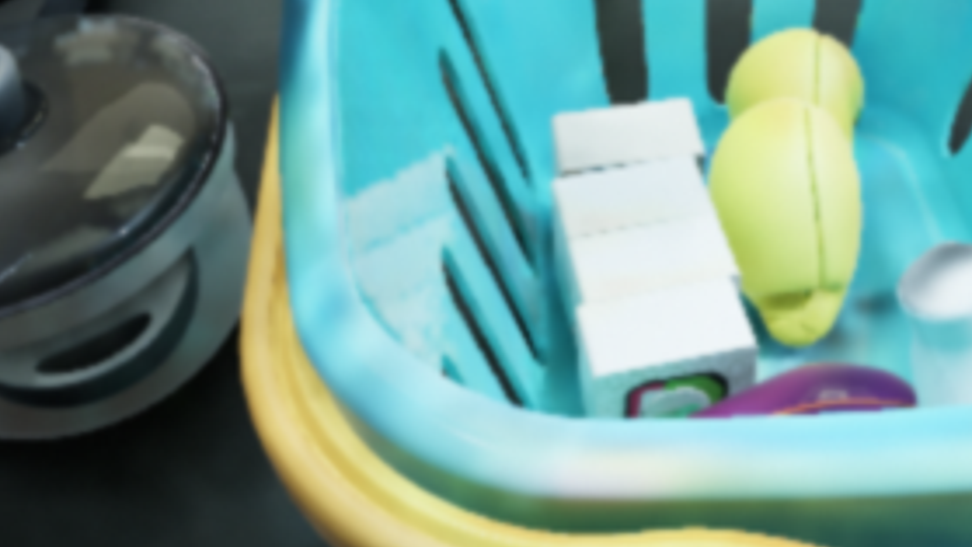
the pot at (179, 318) range from camera (metres): 0.285
the white sushi slice at (628, 273) range from camera (metres): 0.282
the toy produce at (789, 120) range from camera (metres): 0.284
gripper opening for the toy produce at (789, 120) (metres): 0.035
